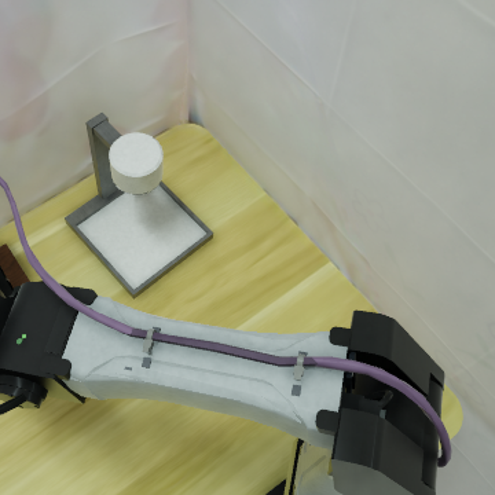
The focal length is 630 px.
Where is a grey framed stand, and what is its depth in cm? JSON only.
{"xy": [123, 242], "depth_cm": 90.7}
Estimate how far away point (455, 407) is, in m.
0.815
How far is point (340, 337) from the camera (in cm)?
37.8
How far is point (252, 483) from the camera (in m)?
0.770
